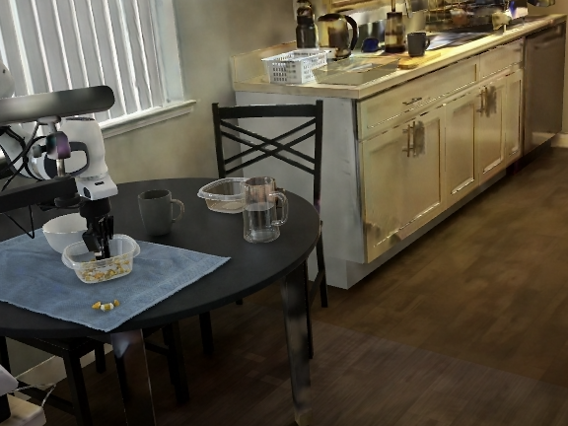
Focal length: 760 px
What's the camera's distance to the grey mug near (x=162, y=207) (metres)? 2.02m
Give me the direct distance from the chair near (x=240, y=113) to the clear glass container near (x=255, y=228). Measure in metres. 1.20m
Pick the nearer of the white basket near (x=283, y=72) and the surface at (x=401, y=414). the surface at (x=401, y=414)
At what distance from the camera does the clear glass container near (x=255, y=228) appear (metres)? 1.93m
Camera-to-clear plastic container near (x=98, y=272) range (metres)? 1.76m
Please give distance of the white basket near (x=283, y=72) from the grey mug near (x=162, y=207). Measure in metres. 1.35m
